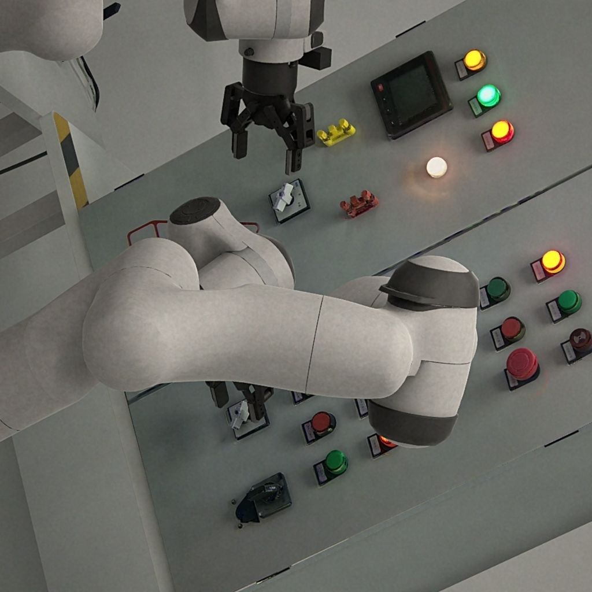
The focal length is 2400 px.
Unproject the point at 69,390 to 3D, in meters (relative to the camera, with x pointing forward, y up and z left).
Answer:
(2.667, -0.105, 0.252)

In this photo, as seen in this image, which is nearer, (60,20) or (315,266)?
(60,20)

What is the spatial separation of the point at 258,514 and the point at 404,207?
46.5cm

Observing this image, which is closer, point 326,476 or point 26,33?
point 26,33

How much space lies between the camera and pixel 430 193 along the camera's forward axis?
10.766 ft

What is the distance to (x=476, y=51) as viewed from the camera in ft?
10.862

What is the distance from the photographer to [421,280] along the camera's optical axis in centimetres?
266.9

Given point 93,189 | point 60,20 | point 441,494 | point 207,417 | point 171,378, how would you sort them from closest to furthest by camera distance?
point 171,378 → point 60,20 → point 441,494 → point 207,417 → point 93,189

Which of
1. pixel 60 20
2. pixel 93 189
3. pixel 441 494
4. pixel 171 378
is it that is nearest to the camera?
pixel 171 378

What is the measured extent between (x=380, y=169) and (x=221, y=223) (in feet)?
1.216

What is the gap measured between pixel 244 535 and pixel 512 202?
575 mm

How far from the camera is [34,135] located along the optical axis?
393.9cm

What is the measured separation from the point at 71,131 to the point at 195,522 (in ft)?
2.427

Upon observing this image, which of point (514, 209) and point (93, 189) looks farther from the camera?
point (93, 189)

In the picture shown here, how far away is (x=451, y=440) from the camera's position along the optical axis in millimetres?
3135

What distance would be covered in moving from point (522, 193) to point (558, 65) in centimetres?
18.8

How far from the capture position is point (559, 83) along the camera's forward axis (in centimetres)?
324.8

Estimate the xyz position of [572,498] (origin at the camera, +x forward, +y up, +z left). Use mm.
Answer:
(3247, -274, -375)

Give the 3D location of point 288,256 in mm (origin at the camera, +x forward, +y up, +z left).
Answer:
(3044, 50, 10)

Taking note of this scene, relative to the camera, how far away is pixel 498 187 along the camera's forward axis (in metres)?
3.236

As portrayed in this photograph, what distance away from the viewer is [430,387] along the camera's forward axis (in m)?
2.684

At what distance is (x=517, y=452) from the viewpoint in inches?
121.47

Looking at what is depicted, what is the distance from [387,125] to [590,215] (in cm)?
34.6
